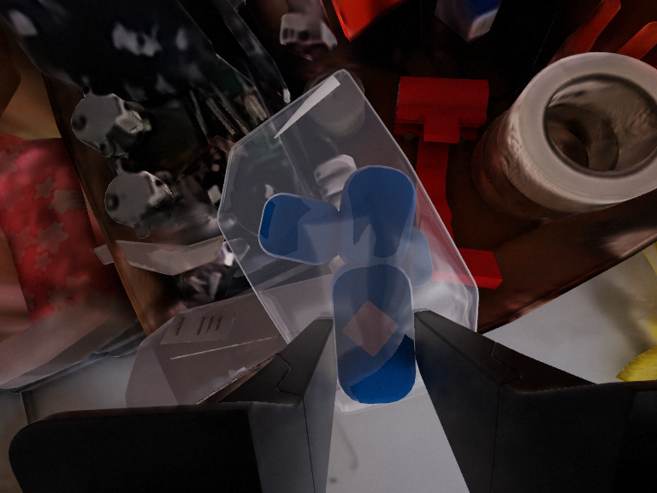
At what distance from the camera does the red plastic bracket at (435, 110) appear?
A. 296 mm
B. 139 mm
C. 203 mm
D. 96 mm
C
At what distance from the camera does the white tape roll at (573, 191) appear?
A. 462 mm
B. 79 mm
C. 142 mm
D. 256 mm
C
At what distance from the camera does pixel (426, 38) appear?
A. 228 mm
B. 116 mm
A
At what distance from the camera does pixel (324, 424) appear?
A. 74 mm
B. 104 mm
A
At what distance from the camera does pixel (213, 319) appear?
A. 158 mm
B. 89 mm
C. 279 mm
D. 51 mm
A
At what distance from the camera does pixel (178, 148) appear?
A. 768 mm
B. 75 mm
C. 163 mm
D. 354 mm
C
